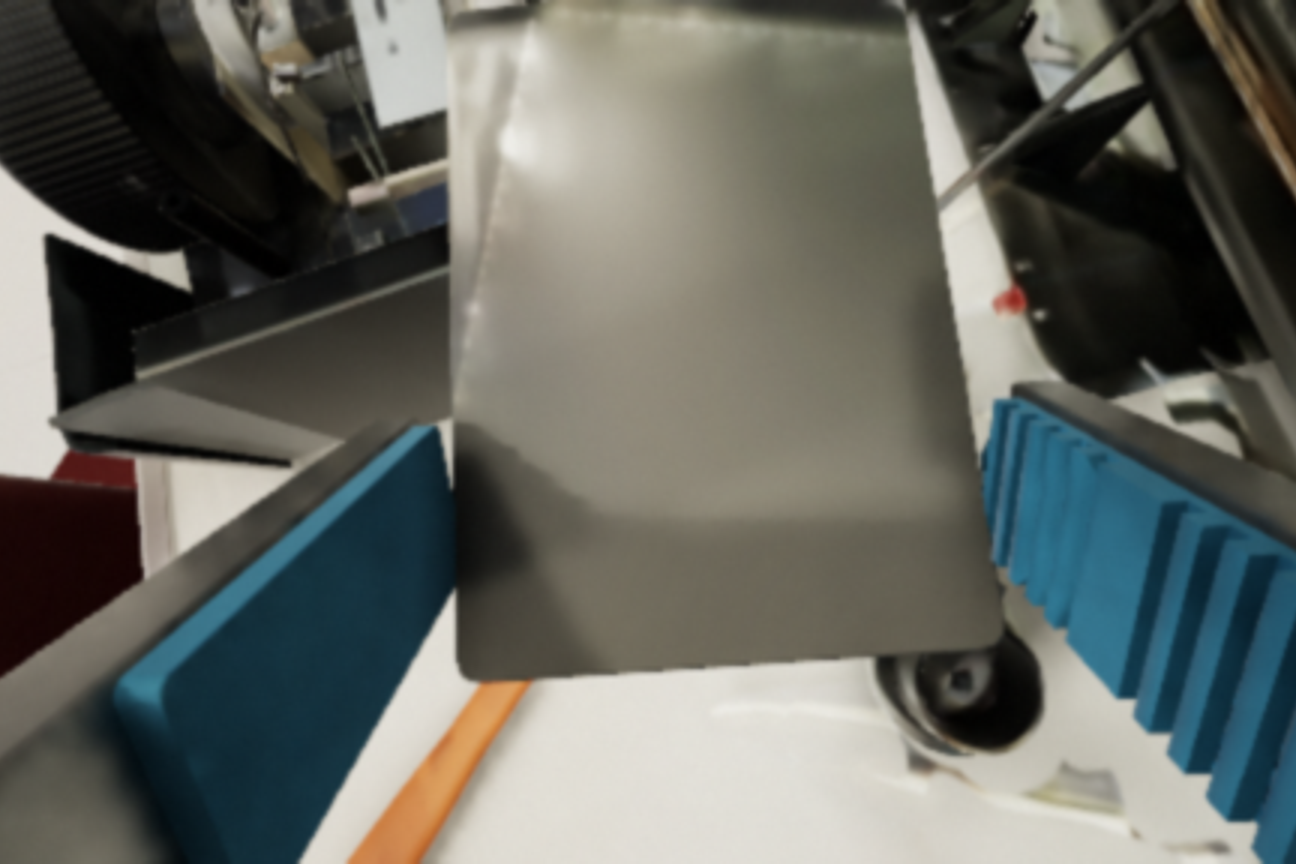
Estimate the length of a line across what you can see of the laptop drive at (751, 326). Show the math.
Physical size ≈ 7.0 cm
Edges: (450, 347), (953, 313)
Size in pixels = sqrt((953 - 450)^2 + (347 - 313)^2) = 504 px
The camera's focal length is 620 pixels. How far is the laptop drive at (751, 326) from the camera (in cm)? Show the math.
Distance from the camera = focal length * physical size / size in pixels = 620 * 7.0 / 504 = 8.6 cm
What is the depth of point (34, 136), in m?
0.174
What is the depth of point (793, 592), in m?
0.080
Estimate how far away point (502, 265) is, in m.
0.089
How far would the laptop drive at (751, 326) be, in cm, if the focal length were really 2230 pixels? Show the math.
Distance from the camera = focal length * physical size / size in pixels = 2230 * 7.0 / 504 = 31.0 cm
